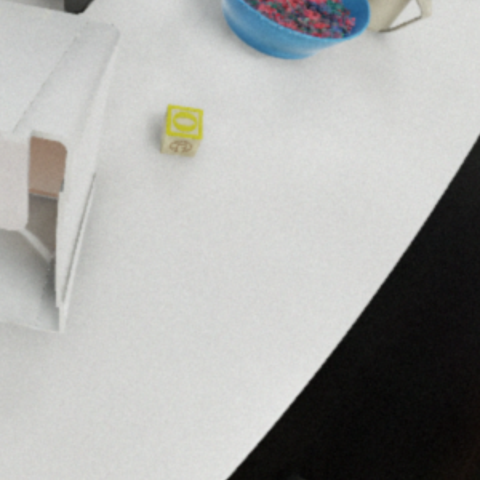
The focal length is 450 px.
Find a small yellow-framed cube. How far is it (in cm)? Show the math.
Pixel: (188, 143)
Endpoints: (179, 154), (185, 107)
Size in the image = √((185 - 179)² + (154 - 107)²) = 47 px
Actual size ≈ 3.9 cm
Distance from the camera = focal length × actual size / size in the image = 450 × 3.9 / 47 = 37.3 cm
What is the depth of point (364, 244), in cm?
39.9
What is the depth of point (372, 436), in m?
1.10
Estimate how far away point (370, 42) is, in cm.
54.4
